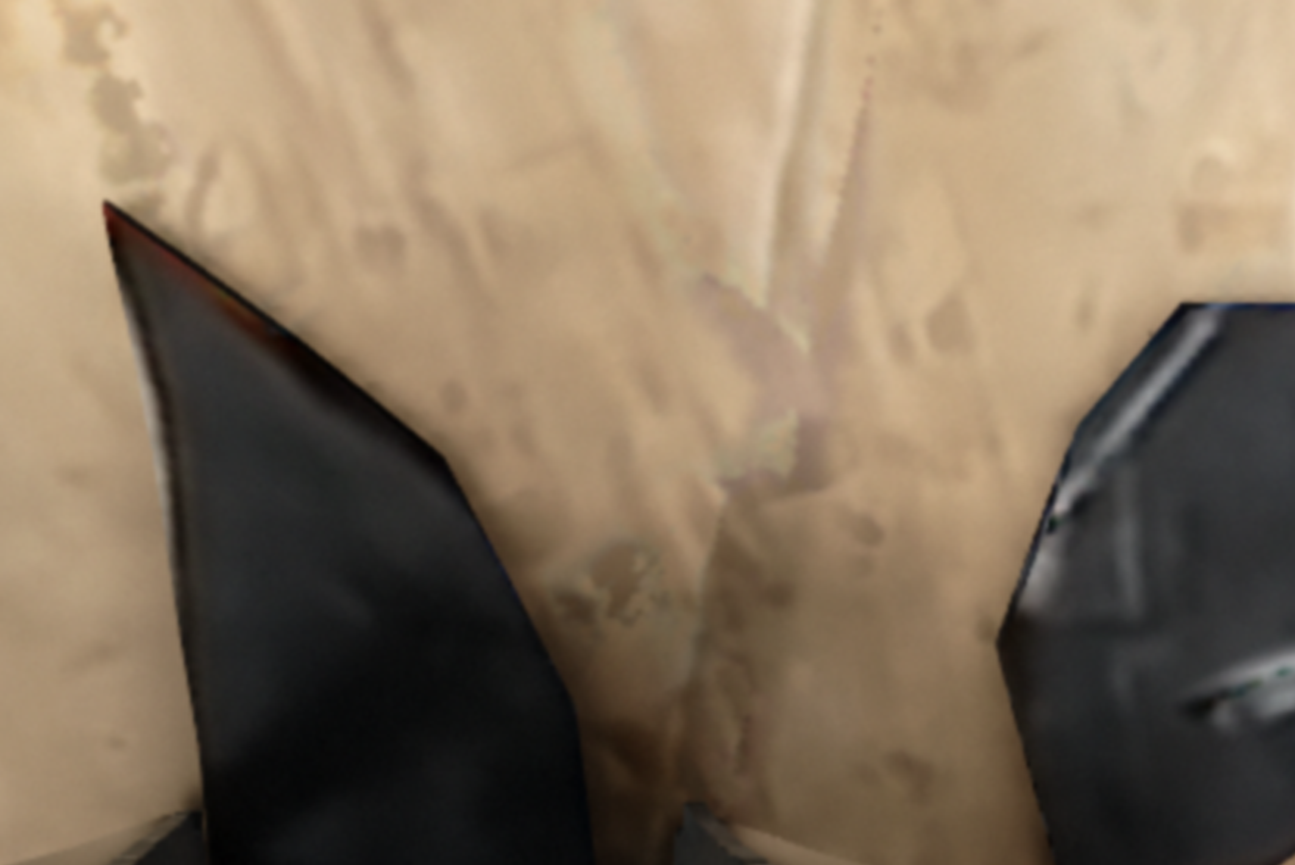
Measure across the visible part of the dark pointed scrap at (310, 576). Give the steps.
True span ≈ 3.7 cm
Endpoints: (175, 598), (492, 547)
Span in the image = sqrt((492 - 175)^2 + (598 - 547)^2) = 321 px
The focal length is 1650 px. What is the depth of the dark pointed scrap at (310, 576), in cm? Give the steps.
Depth = focal length * true span / span in the image = 1650 * 3.7 / 321 = 19.0 cm
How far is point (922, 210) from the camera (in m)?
0.175
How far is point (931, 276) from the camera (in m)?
0.178
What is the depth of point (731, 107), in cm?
17.0
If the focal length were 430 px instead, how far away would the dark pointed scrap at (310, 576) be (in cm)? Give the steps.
Depth = focal length * true span / span in the image = 430 * 3.7 / 321 = 5.0 cm
